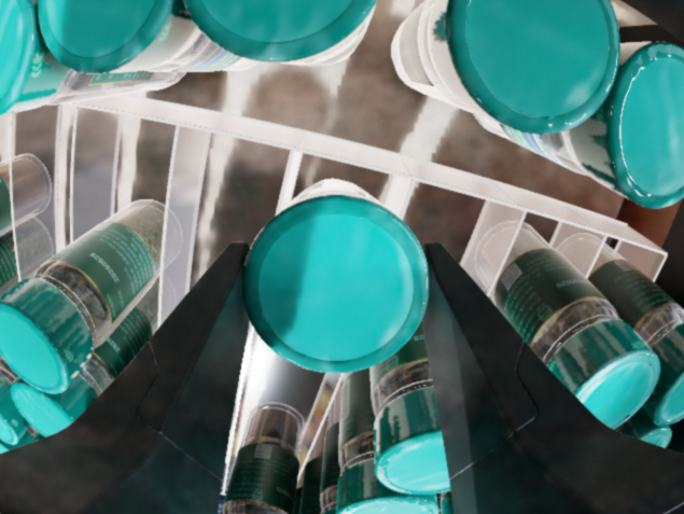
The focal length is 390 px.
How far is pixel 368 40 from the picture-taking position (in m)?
0.163

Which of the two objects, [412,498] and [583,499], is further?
[412,498]

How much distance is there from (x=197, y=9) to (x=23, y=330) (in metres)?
0.116

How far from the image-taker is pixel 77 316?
11.5cm

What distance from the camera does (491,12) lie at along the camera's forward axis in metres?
0.059

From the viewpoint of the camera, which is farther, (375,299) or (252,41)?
(375,299)

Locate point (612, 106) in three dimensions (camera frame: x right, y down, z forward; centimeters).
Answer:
(5.9, -3.1, 6.5)

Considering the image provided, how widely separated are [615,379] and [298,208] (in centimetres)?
10.9

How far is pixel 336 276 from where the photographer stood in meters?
0.083

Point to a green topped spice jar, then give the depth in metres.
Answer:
[371,279], 0.083 metres

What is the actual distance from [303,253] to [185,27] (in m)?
0.060

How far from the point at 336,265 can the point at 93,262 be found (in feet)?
0.364

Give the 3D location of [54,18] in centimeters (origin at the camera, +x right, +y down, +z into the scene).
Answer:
(-6.8, -5.4, 6.1)

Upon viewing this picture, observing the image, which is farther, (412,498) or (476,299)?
(412,498)

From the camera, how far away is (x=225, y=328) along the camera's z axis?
0.244 feet

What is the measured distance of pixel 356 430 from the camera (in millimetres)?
159

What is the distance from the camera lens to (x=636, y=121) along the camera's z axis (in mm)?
66

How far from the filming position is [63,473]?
35 millimetres
